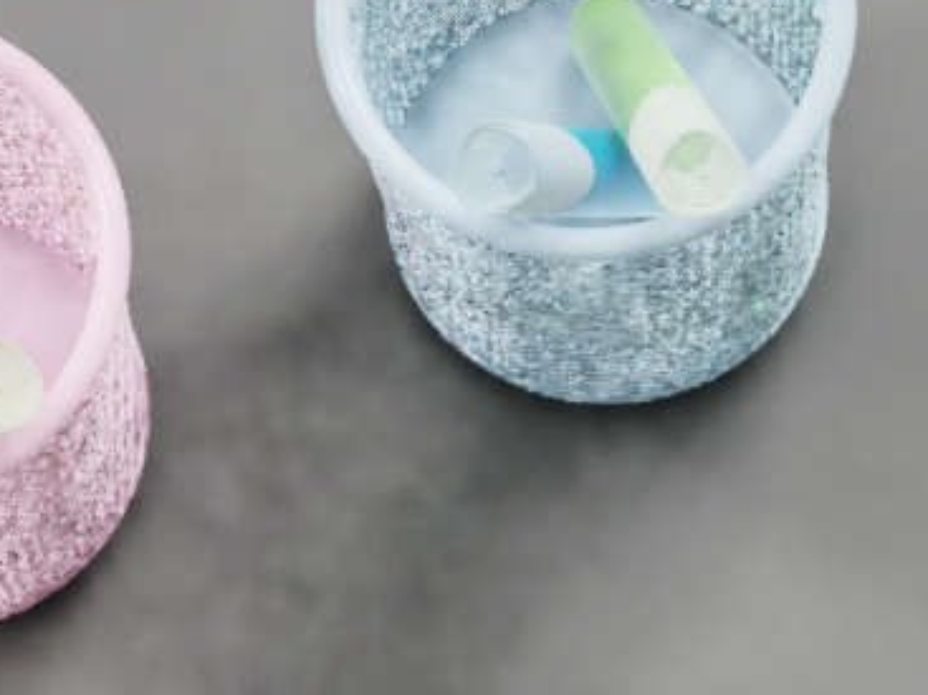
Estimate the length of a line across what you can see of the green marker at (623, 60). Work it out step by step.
Real size ≈ 1.5 cm
Edge pixels: (590, 83), (659, 36)
Apparent size = √((659 - 590)² + (83 - 36)²) = 83 px
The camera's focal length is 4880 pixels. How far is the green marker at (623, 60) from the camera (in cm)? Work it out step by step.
Depth = focal length × real size / apparent size = 4880 × 1.5 / 83 = 88.2 cm
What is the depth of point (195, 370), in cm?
90.3
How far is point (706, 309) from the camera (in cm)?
85.5
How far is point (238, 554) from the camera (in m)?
0.891
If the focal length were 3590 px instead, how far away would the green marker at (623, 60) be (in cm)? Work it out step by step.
Depth = focal length × real size / apparent size = 3590 × 1.5 / 83 = 64.9 cm
